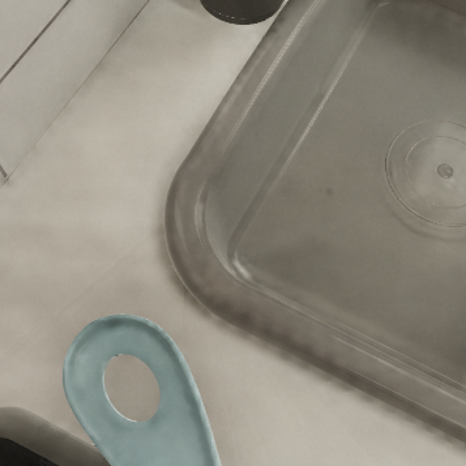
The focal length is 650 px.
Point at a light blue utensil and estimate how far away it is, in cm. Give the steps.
Location: (136, 443)
Edge pixels: (78, 421), (194, 382)
Span in the image = sqrt((194 - 78)^2 + (421 - 382)^2) = 122 px
Real span ≈ 2.9 cm
Depth = focal length * real span / span in the image = 650 * 2.9 / 122 = 15.5 cm
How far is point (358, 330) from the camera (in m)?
0.274
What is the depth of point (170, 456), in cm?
15.3
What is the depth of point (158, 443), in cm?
15.4
